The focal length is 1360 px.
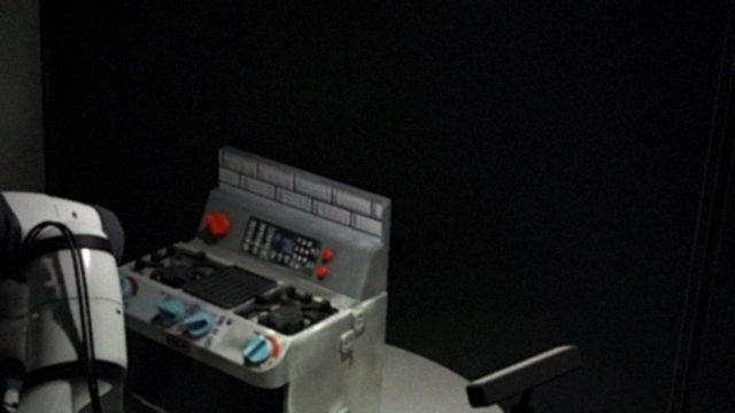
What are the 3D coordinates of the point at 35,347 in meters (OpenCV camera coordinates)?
(-0.380, 0.161, 1.549)

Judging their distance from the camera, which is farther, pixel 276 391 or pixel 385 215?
pixel 276 391

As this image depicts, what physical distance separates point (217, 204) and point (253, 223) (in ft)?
0.28

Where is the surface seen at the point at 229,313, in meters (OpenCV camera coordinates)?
(-0.211, 0.163, 2.064)

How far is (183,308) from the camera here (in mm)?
2089

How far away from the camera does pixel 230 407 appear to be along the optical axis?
7.364ft

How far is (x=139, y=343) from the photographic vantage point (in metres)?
2.27

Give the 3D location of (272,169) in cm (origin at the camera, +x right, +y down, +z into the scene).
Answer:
(-15.6, -6.1, 223.1)

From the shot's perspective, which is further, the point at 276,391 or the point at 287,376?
the point at 276,391

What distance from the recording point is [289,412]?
203.8 cm

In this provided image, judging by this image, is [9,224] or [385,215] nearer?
[9,224]

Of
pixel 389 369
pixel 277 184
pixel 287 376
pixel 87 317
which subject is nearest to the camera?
pixel 87 317

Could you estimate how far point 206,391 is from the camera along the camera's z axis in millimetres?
2289

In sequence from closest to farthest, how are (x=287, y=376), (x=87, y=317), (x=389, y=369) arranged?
(x=87, y=317) → (x=287, y=376) → (x=389, y=369)

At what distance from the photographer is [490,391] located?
5.256 ft

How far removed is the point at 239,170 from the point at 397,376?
61.3cm

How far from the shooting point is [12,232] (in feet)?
5.26

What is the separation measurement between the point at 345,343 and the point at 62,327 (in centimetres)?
64.2

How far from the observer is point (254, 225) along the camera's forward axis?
2.25 meters

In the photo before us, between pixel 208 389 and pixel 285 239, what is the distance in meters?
0.30

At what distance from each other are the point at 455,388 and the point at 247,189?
0.64 m

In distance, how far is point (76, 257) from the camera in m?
1.54

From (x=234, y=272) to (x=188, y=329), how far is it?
0.553 ft
